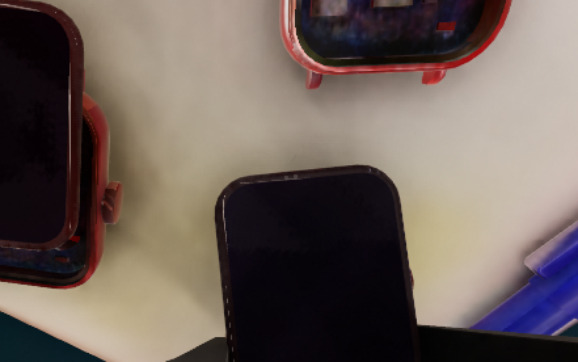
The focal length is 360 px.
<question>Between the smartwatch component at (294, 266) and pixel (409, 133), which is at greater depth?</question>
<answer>Pixel (409, 133).</answer>
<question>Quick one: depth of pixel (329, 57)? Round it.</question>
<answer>0.07m.</answer>
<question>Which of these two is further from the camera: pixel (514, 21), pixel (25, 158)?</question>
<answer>Pixel (514, 21).</answer>
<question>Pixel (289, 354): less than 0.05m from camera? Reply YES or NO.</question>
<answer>NO.</answer>
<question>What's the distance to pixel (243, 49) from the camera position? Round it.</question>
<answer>0.07m.</answer>
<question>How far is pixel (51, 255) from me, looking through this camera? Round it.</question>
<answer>0.07m.</answer>
